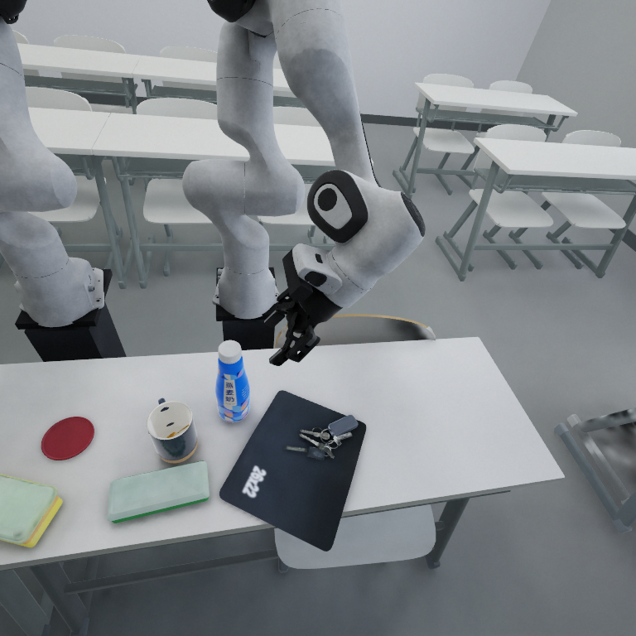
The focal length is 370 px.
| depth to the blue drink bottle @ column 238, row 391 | 72 centimeters |
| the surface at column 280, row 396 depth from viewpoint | 85 centimeters |
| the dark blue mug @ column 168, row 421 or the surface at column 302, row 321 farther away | the dark blue mug @ column 168, row 421 |
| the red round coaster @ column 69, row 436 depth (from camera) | 73 centimeters |
